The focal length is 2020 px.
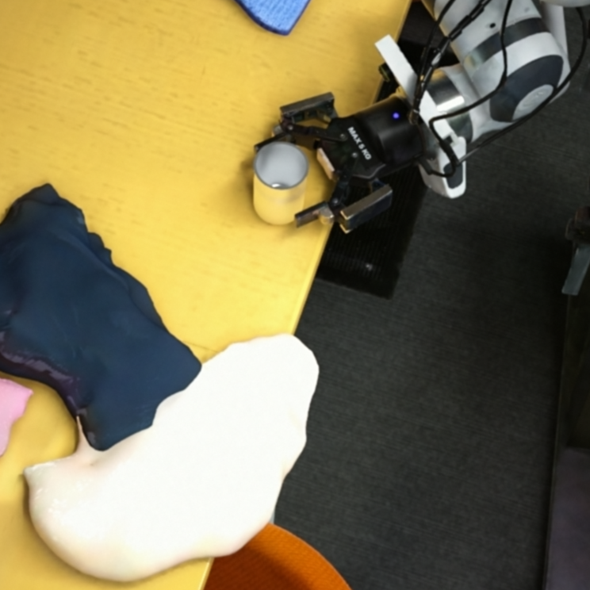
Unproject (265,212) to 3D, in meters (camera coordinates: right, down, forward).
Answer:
(-0.031, -0.087, 2.141)

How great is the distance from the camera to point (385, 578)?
2771mm

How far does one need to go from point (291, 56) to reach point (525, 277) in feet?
2.759

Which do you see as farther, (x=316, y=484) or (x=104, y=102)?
(x=316, y=484)

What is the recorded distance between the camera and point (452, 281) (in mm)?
2977

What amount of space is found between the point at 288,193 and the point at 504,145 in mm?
1046

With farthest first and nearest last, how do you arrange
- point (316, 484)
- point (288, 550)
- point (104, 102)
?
point (316, 484) > point (104, 102) > point (288, 550)

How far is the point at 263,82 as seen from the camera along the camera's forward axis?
2.239 metres

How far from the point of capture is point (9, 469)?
2027mm

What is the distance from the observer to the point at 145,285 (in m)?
2.124

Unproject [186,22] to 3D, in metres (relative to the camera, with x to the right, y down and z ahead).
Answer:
(-0.121, -0.306, 2.271)

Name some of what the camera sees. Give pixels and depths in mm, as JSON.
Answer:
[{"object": "navy cloth", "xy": [105, 361], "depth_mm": 2011}, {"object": "cream cloth", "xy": [90, 513], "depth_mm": 1958}, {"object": "metal cup", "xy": [288, 178], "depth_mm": 2165}]

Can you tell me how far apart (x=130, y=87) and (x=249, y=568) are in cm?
54.5

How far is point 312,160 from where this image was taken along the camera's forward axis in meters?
2.198

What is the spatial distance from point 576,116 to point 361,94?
0.946 meters

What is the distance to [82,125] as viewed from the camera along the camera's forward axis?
86.87 inches

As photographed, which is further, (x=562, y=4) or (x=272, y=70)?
(x=272, y=70)

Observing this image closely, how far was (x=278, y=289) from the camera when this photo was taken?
2.127 meters
